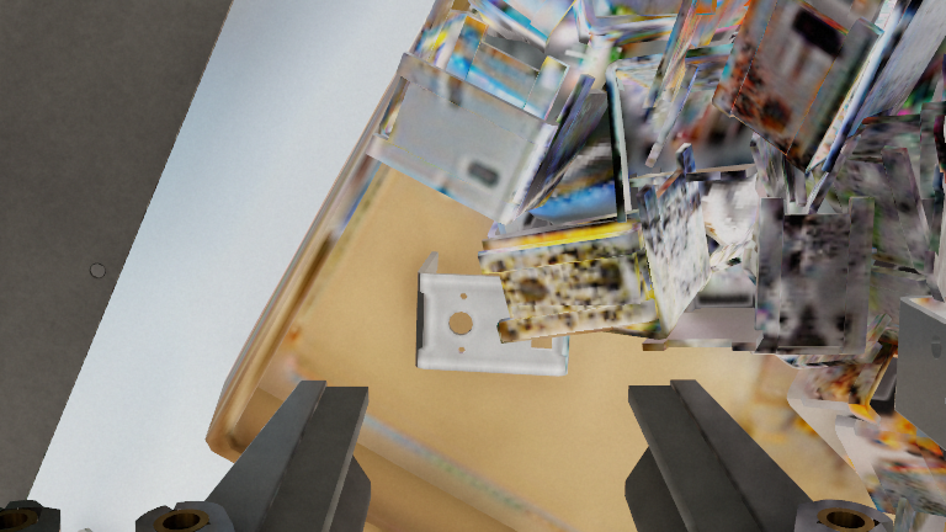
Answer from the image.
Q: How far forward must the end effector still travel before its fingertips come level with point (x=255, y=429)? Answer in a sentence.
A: The fingertips would come level with point (x=255, y=429) after a forward move of 51 millimetres.
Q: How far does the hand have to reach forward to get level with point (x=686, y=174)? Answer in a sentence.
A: The approach-axis offset between the TCP and point (x=686, y=174) is 18 millimetres.
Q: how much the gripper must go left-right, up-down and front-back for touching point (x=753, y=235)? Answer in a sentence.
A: In gripper coordinates, the offset from the fingertips to point (x=753, y=235) is 51 millimetres right, 33 millimetres up and 24 millimetres forward.
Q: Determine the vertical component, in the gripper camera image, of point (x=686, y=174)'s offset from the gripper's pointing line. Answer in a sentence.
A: In the gripper frame, the vertical correction needed to align with point (x=686, y=174) is 46 millimetres up.
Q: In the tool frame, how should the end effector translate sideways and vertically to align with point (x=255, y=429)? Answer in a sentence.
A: The sideways and vertical offset from the gripper's axis to point (x=255, y=429) is 56 millimetres left and 19 millimetres down.
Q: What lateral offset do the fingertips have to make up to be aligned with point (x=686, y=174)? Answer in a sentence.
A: Lining my fingers up with point (x=686, y=174) takes a sideways move of 36 millimetres right.
